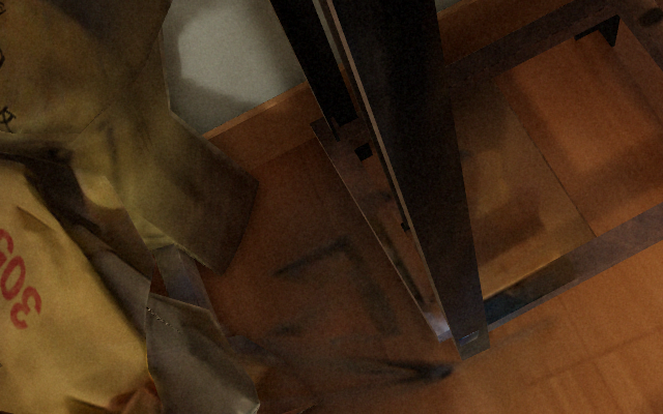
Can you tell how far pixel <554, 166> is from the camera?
approximately 0.91 meters
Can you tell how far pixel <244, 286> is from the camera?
approximately 0.94 meters
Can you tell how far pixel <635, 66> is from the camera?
approximately 0.94 meters
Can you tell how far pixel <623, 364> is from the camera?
approximately 0.82 meters
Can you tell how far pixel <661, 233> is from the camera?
approximately 0.76 meters
